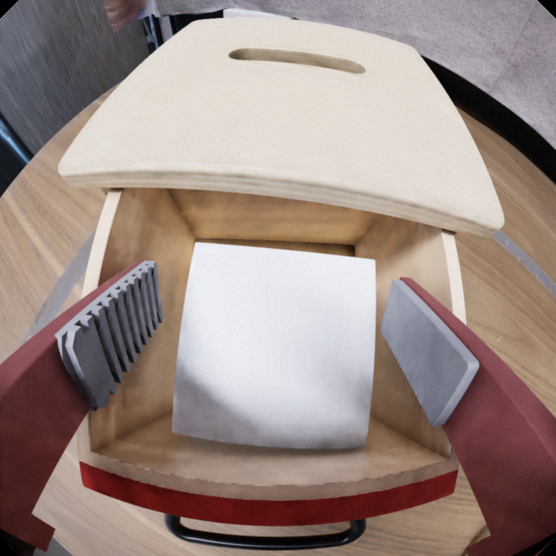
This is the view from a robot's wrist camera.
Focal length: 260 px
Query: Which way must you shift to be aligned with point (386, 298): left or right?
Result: Right
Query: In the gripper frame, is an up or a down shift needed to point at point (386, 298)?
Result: Down
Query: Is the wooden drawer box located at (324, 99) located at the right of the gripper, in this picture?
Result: Yes
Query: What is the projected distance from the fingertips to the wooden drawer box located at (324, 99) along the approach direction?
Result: 2.0 cm
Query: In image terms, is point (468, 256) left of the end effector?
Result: No
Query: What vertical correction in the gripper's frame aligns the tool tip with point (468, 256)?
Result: Down 1.8 cm
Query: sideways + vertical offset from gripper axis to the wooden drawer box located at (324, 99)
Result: Right 1.7 cm, up 6.2 cm
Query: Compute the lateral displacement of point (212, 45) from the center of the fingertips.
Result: Left 3.0 cm
